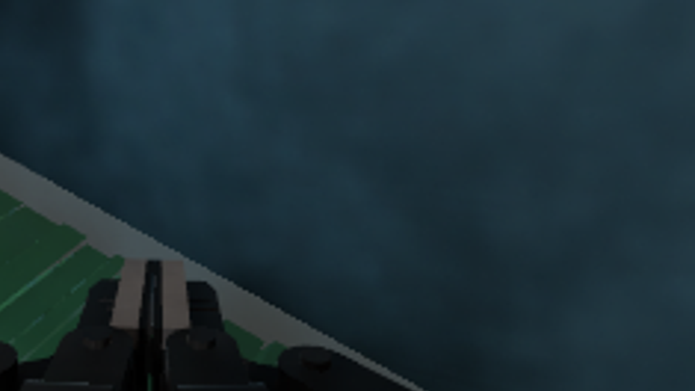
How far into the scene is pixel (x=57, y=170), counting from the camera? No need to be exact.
20 centimetres
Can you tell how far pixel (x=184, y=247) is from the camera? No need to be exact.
20 centimetres
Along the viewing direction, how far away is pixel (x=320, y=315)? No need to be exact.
20 centimetres
